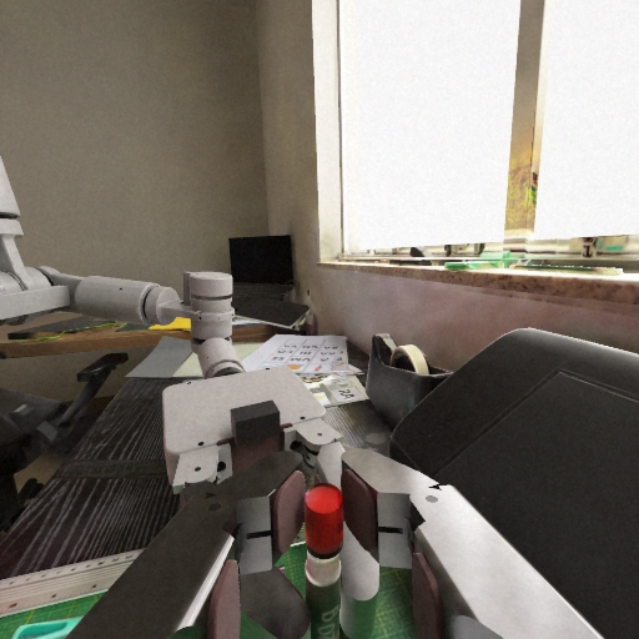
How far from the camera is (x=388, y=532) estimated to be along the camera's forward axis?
0.474 feet

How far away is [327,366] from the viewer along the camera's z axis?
26.62 inches

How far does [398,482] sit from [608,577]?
9.5 cm

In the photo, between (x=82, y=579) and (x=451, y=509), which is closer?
(x=451, y=509)

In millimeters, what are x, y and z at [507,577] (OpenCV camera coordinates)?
(54, 74, 95)

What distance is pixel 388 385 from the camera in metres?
0.47

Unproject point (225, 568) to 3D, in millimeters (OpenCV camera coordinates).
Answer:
(-30, 79, 106)

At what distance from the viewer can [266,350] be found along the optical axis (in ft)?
2.67

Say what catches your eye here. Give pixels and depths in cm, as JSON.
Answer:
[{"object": "red glue cap", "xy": [327, 497], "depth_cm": 16.5}]

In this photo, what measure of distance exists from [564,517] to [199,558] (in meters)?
0.18

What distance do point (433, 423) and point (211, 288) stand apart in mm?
372

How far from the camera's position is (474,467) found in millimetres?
218

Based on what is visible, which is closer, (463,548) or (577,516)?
(463,548)

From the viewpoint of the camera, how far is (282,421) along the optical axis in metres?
0.32

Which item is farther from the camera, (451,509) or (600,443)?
(600,443)

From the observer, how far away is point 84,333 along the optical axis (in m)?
1.08

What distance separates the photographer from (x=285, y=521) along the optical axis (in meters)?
0.15

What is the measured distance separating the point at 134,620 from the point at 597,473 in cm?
21.5
